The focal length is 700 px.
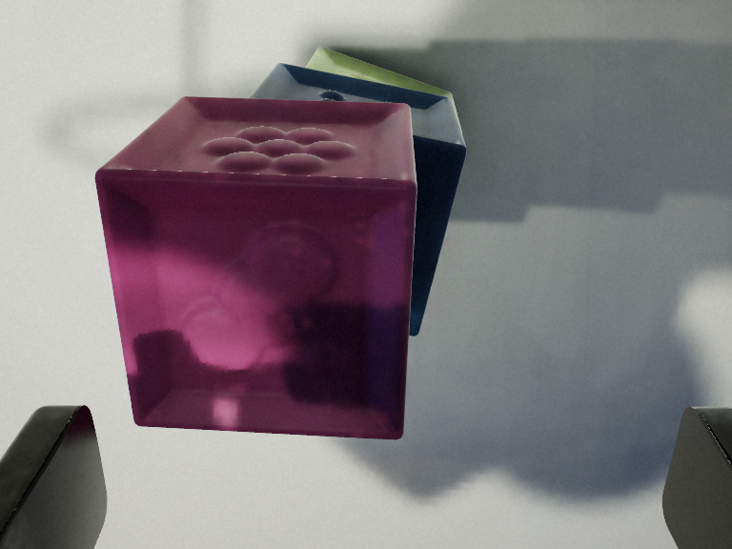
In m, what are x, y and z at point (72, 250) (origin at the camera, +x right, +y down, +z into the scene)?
(-0.127, -0.011, 0.302)

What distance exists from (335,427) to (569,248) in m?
0.185

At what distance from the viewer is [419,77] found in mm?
262

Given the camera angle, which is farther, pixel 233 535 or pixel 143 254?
pixel 233 535

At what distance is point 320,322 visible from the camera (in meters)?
0.129

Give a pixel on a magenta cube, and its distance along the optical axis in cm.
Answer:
(311, 295), 12.5 cm

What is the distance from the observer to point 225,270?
0.124m

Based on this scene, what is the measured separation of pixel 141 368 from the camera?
132 mm

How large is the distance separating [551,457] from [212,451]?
17.0 centimetres

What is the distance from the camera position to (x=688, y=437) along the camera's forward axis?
0.099 m

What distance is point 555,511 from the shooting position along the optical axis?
1.182 feet

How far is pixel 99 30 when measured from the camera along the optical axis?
10.19 inches

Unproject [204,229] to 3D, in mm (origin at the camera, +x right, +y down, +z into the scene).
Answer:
(-28, -8, 121)

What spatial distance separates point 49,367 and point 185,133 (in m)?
0.232

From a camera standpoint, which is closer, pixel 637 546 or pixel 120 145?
pixel 120 145

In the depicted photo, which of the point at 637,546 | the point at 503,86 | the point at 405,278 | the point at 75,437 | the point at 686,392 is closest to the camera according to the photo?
the point at 75,437

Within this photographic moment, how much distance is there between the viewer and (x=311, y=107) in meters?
0.157

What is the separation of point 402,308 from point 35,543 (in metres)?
0.066
